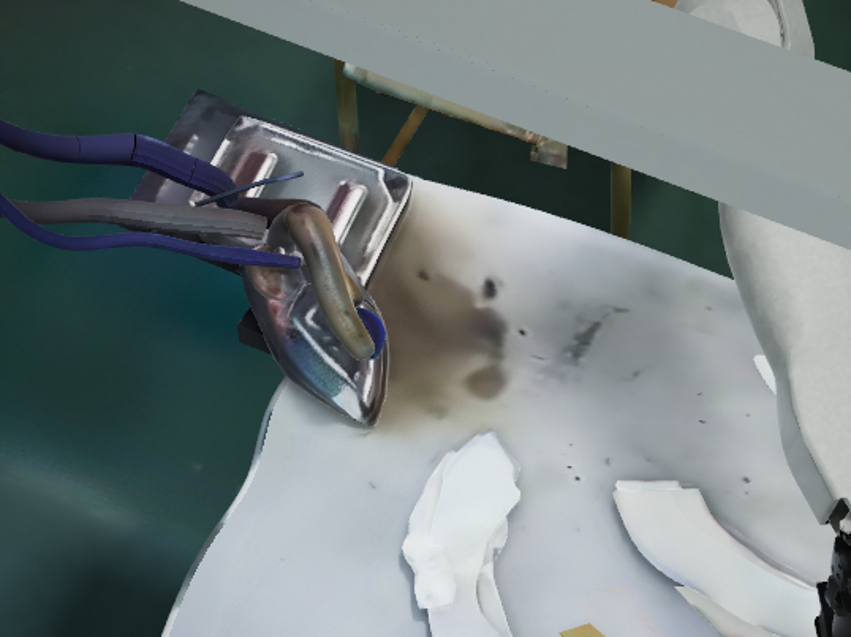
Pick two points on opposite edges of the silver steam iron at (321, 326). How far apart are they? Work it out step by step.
Physical size ≈ 23.6 cm
Edge pixels: (257, 197), (371, 425)
Size in pixels = sqrt((371 - 257)^2 + (425 - 197)^2) = 255 px
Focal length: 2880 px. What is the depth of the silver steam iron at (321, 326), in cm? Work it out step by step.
Depth = focal length * physical size / size in pixels = 2880 * 23.6 / 255 = 266.5 cm
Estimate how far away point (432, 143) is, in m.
3.788
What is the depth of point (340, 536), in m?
2.529
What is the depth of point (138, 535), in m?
3.448
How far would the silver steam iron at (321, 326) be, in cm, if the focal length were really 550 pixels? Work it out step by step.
Depth = focal length * physical size / size in pixels = 550 * 23.6 / 255 = 50.9 cm
